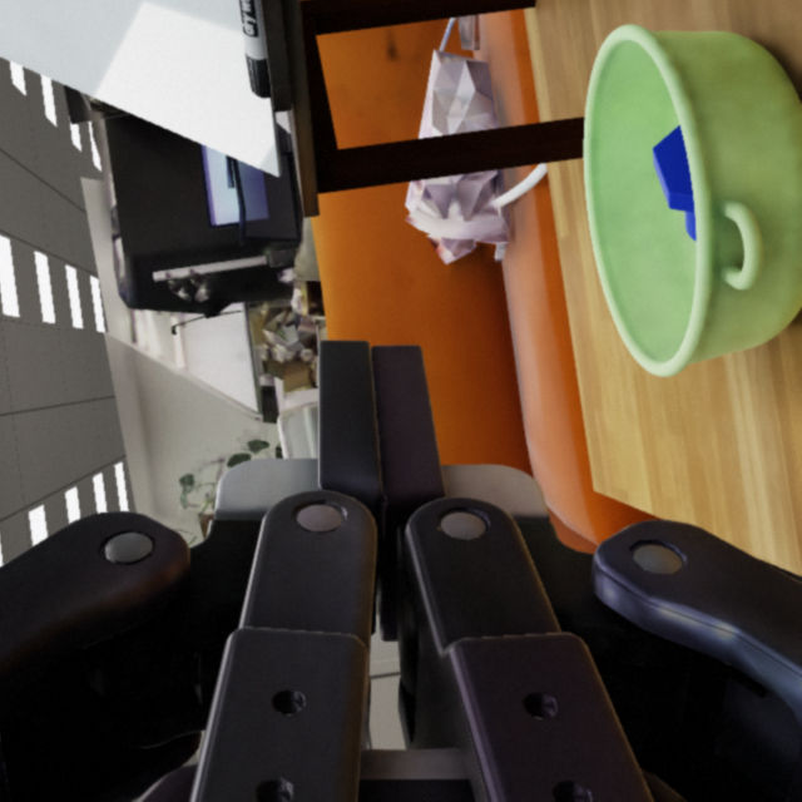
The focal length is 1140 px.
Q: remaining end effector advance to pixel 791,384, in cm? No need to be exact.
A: Around 30 cm
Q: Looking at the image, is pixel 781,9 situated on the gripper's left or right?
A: Right
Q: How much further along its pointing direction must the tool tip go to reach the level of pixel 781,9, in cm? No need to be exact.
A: Around 33 cm
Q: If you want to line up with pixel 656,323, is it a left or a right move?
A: Right
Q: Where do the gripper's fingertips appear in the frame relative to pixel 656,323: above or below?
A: Below
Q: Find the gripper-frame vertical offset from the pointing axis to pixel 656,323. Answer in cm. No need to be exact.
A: Down by 16 cm
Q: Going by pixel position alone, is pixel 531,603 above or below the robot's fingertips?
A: Below
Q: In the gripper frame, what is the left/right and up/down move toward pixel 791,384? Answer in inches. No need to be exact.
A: Right by 8 in / down by 6 in
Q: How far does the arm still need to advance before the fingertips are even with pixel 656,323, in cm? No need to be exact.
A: Around 36 cm
